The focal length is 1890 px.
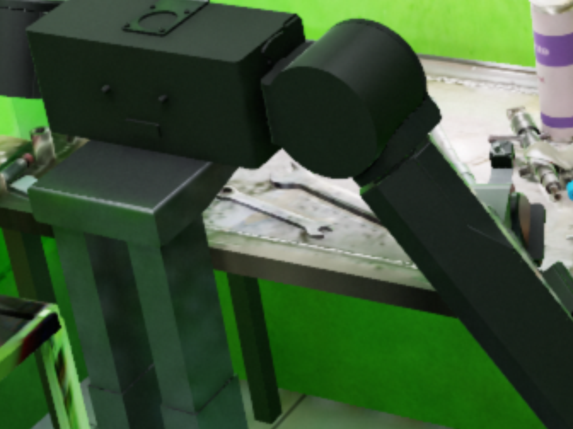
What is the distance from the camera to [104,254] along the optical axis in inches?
74.17

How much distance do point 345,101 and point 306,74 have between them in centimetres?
4.5

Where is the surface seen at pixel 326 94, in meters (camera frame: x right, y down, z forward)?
(0.037, -0.110, 1.724)

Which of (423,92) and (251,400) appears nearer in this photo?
(423,92)

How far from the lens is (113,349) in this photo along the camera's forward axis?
1.92 m

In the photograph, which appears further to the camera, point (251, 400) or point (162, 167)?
point (251, 400)

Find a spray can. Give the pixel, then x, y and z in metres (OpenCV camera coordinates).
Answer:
(560, 57), at (0.351, -0.202, 2.413)

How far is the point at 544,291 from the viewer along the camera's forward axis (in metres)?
1.75

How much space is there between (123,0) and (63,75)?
9.9 centimetres

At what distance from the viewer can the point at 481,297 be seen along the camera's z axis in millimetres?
1757

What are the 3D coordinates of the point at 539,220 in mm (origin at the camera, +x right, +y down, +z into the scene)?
(286, 7, 2128)

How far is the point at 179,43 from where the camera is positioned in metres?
1.80

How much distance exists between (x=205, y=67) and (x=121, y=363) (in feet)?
1.15

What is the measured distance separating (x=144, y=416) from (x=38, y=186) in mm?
294

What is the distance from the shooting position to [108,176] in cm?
183.6

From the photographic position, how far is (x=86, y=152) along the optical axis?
6.188ft

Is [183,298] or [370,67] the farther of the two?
[183,298]

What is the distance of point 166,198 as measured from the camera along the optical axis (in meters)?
1.78
